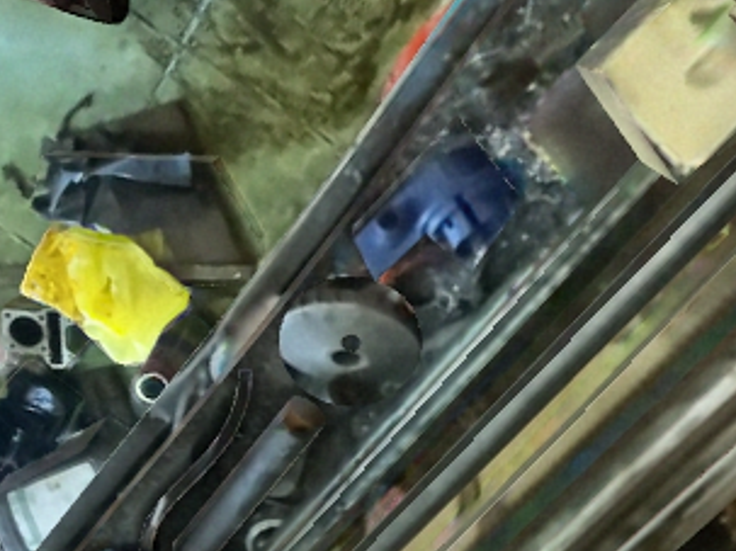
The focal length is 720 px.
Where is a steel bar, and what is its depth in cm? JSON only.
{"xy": [195, 540], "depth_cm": 53.2}
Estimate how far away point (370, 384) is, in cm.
51.9
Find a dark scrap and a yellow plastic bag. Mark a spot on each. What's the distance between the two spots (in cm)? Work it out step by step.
Dark scrap: pixel (212, 229), depth ≈ 98.0 cm
Yellow plastic bag: pixel (125, 277), depth ≈ 96.7 cm
Gap in the image plane ≈ 13.2 cm
Depth gap = 98.0 - 96.7 = 1.3 cm
Distance = √(gap in the image plane² + depth gap²) = √(13.2² + 1.3²) = 13.3 cm
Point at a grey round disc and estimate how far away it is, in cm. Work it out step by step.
Pixel: (312, 358)
Edge pixels: (279, 341), (422, 341)
Apparent size = 422 - 279 = 143 px
True size ≈ 10.1 cm
Distance = focal length × true size / apparent size = 720 × 10.1 / 143 = 50.9 cm
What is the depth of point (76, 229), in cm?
96.6
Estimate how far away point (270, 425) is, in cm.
51.3
